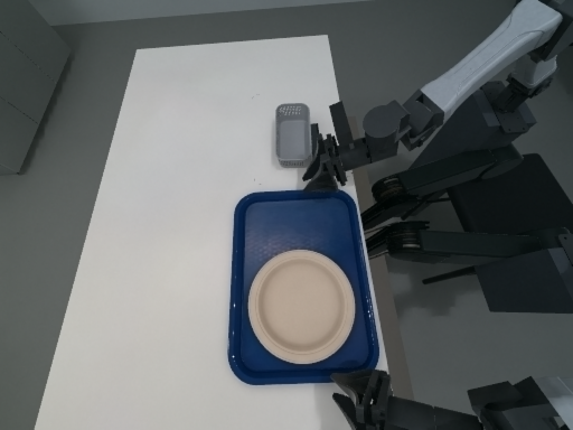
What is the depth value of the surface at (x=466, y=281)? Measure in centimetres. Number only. 122.5
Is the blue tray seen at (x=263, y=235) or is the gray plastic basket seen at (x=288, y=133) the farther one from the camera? gray plastic basket
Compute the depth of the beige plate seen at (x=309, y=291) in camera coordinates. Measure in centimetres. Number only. 52.2
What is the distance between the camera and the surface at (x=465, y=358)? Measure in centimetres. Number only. 110.1
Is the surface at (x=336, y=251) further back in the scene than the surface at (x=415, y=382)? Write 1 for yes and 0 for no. 0
